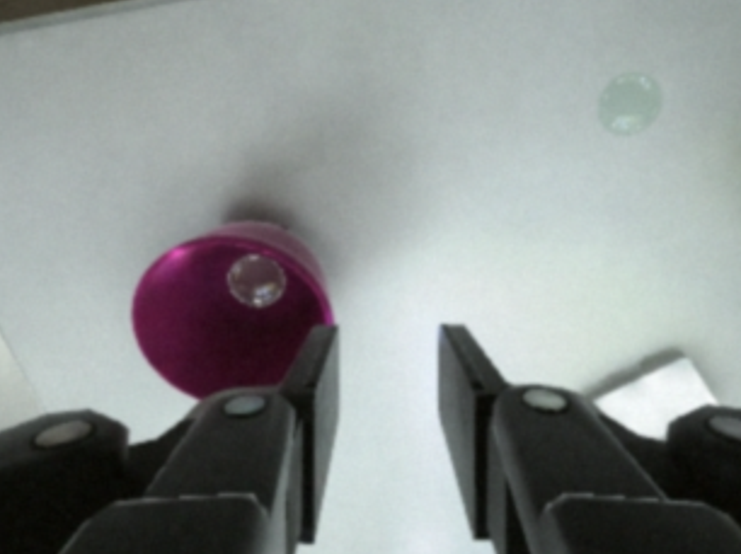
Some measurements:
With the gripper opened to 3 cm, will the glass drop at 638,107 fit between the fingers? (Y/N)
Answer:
Y
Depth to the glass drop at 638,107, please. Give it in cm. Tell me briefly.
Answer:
Looks like 12.6 cm.
